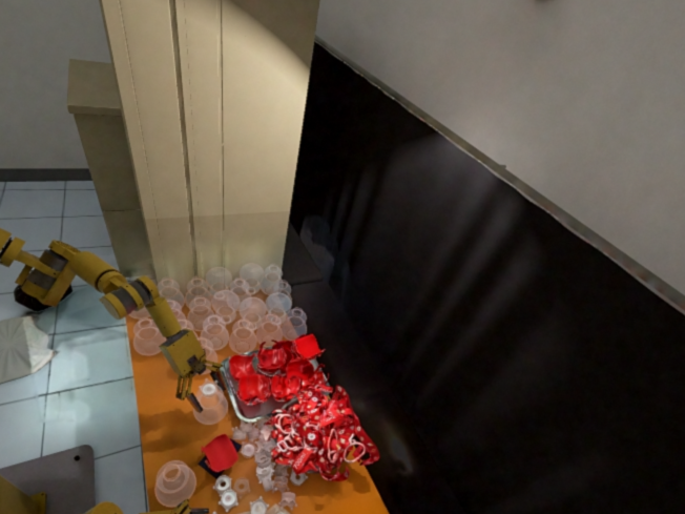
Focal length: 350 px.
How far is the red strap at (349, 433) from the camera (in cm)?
101.2
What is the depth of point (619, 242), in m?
0.676
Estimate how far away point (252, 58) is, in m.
0.938
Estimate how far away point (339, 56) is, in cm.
134.3
